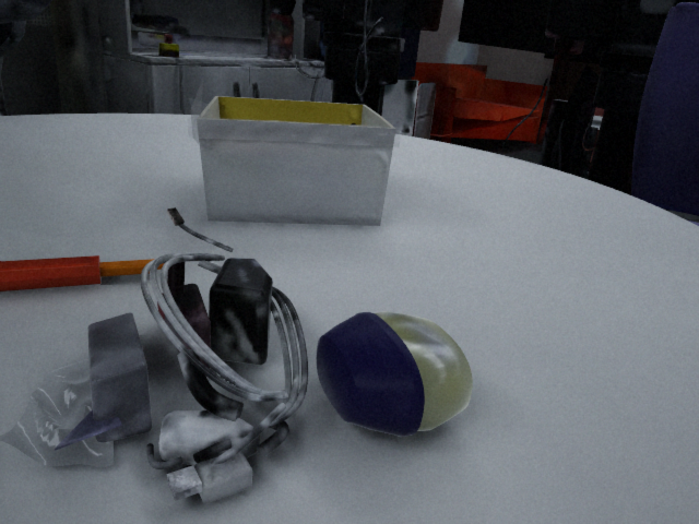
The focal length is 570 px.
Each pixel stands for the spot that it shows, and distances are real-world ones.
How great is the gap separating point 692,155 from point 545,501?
1.381 meters

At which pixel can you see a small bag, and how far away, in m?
(95, 416), 0.257 m

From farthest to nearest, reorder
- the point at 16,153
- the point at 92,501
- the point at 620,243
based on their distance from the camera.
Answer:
the point at 16,153 > the point at 620,243 > the point at 92,501

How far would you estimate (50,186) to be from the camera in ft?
2.073

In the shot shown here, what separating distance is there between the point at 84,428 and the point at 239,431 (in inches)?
2.70

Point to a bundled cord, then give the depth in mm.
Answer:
(238, 318), 321 mm

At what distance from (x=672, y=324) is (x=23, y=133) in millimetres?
901

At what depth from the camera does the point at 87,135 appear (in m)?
0.891

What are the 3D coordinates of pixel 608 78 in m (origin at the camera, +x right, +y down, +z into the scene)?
(0.798, -0.566, 1.742)

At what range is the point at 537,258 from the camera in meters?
0.535

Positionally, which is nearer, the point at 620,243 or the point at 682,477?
the point at 682,477

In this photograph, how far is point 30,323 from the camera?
1.177 ft

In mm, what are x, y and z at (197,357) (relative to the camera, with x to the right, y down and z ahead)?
(-74, 47, 276)

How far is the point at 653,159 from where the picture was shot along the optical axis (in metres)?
1.411

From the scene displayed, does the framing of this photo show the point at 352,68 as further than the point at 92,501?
Yes

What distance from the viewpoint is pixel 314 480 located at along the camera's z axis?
0.830ft

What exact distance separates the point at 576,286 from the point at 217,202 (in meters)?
0.339

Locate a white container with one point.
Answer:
[251, 170]

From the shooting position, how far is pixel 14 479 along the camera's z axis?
241mm

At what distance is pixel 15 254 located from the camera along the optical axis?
454mm
